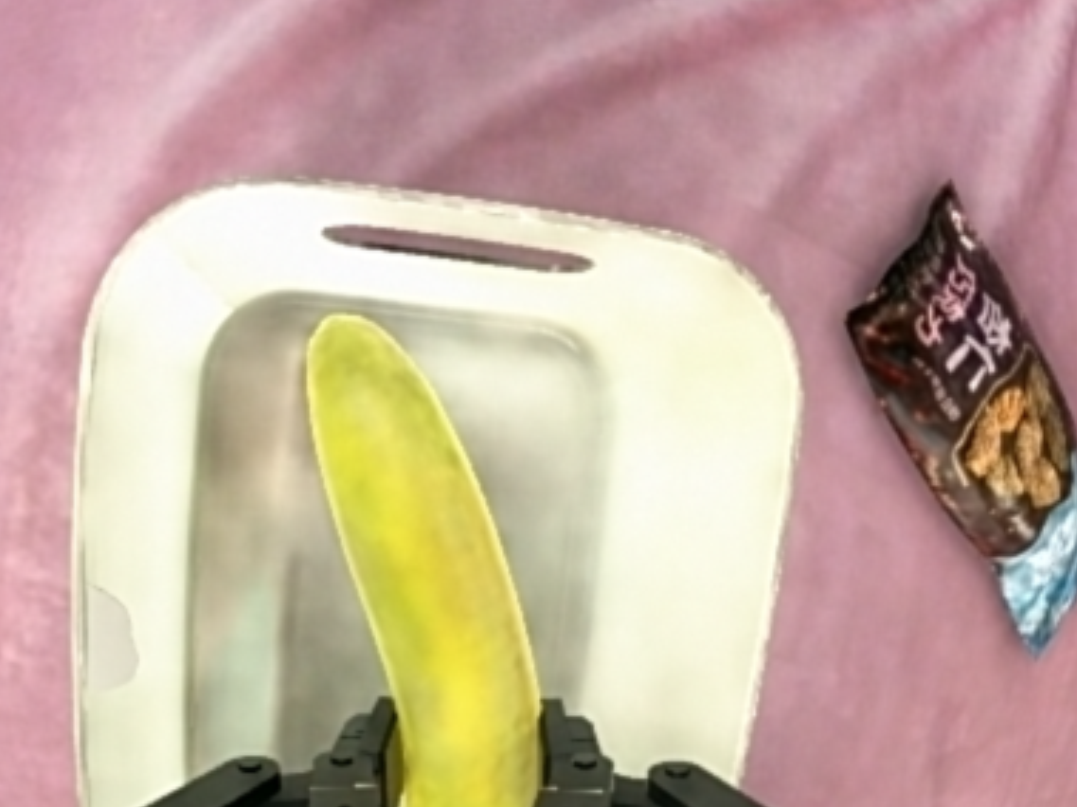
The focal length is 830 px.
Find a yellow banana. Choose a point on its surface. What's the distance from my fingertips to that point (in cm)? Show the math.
Where the fingertips would meet: pixel (469, 742), depth ≈ 19.5 cm
Yellow banana: pixel (433, 538), depth ≈ 17.0 cm
Forward = object depth − fingertip depth = 17.0 − 19.5 = -2.5 cm
Right of the fingertips ≈ -0.6 cm
Down from the fingertips ≈ -5.6 cm
Straight-line distance = √(forward² + right² + down²) = √((-2.5)² + (-0.6)² + (-5.6)²) = 6.2 cm
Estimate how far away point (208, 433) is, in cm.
26.2
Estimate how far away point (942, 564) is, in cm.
33.3
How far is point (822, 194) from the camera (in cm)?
31.3
